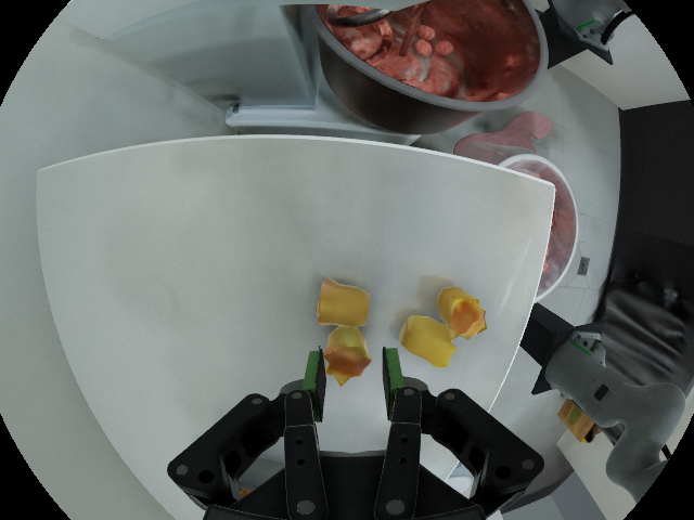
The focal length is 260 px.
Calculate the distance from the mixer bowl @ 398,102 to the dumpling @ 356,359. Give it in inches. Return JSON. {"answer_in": 16.1}
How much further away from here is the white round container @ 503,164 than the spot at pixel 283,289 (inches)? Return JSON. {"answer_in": 7.2}
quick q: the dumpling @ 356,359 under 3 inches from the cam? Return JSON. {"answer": false}
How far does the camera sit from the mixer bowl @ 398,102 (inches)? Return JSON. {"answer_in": 15.0}
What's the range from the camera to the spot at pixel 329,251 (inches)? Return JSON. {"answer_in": 7.0}
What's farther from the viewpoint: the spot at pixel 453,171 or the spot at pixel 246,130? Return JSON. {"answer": "spot at pixel 246,130"}
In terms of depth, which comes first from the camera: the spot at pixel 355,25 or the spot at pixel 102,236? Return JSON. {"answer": "spot at pixel 102,236"}
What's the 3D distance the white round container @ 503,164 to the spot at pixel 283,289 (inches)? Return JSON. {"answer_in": 15.9}
